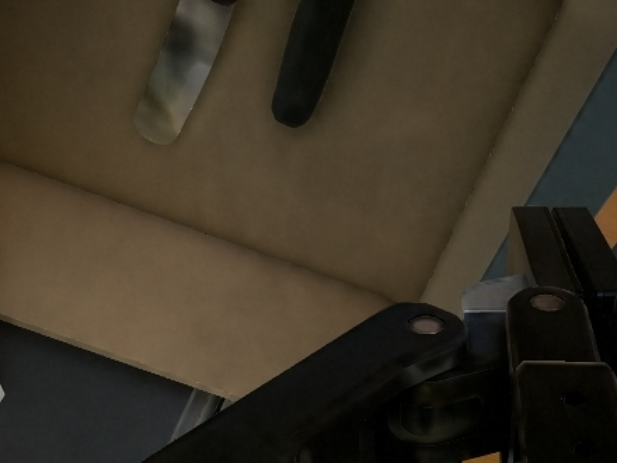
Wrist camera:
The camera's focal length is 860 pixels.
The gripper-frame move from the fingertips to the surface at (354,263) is 2.2 in to the left, 7.8 in down and 15.6 in forward.
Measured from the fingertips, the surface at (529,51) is 10.3 in away.
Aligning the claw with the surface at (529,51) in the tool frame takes 1.5 in to the right and 0.7 in down.
